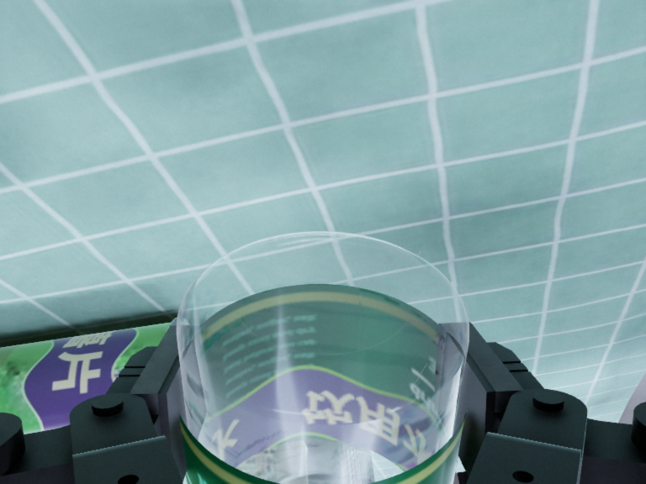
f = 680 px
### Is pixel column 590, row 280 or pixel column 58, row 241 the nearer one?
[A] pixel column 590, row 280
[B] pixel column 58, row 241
B

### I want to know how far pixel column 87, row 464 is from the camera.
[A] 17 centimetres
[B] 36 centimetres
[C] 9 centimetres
C

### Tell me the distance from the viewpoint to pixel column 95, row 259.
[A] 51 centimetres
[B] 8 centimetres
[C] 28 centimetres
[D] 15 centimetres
C

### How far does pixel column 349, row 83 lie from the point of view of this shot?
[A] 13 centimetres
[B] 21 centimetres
B

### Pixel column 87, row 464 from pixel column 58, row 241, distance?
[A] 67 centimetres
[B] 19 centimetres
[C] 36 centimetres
B

